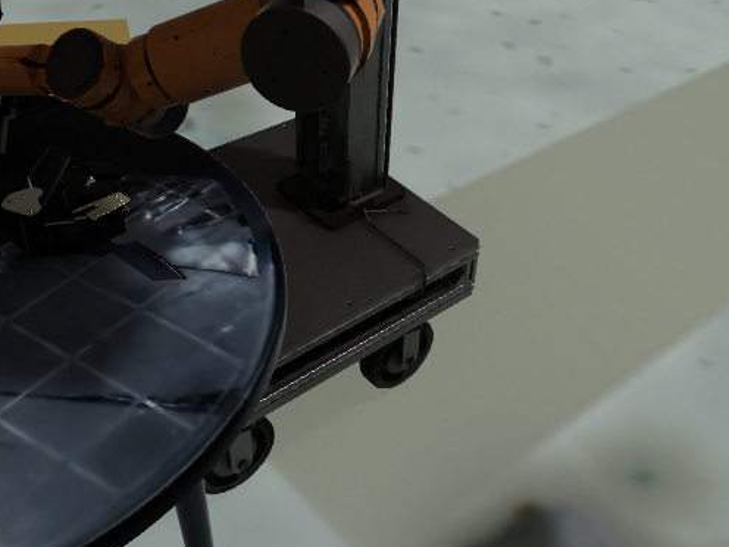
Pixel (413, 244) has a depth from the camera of 170 cm.
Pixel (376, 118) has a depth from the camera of 172 cm.
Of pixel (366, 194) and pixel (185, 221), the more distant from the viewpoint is pixel (366, 194).
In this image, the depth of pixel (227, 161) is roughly 188 cm.
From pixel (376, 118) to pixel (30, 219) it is 73 cm.
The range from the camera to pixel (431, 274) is 167 cm.
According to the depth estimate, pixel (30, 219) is 116 cm from the camera.
